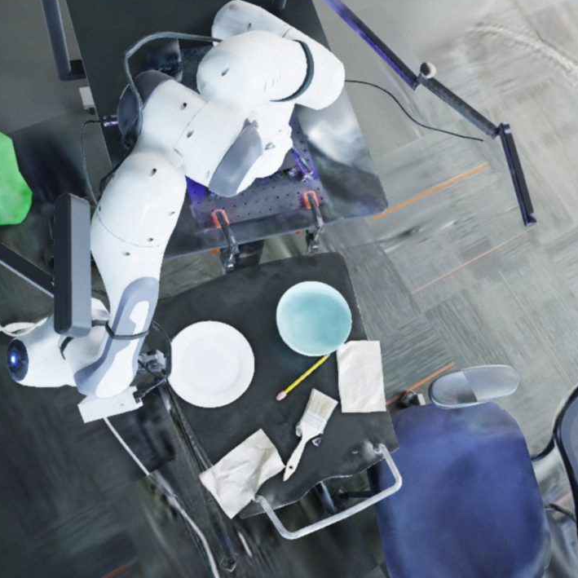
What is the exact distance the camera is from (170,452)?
2.064 metres

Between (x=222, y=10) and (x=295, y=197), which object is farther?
(x=295, y=197)

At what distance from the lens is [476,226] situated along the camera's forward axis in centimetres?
253.4

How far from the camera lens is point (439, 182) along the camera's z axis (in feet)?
8.425

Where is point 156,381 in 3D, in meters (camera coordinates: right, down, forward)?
(-0.397, 0.278, 2.034)

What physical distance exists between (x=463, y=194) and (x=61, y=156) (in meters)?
1.467

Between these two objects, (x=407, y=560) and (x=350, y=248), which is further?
(x=350, y=248)

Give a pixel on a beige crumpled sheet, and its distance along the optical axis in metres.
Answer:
(230, 476), 1.386 metres

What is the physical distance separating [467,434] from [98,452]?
108.6 centimetres

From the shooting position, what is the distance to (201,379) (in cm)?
144.6

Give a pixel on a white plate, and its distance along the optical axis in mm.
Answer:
[218, 372], 1457 mm

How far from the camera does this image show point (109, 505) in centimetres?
198.4

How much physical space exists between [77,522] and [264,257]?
1.015 m

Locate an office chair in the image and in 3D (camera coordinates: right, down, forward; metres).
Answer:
[452, 473], at (0.431, 0.487, 1.727)

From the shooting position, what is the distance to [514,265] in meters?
2.509

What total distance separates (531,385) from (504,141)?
119.5cm

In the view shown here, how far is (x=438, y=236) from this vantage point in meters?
2.488

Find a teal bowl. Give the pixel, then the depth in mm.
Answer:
(303, 307), 1542 mm

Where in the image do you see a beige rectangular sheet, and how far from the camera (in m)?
(364, 379), 1.510 m

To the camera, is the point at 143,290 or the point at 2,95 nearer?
the point at 143,290

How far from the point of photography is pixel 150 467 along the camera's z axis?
2.039 meters

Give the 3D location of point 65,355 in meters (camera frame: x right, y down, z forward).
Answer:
(-0.361, 0.109, 1.109)
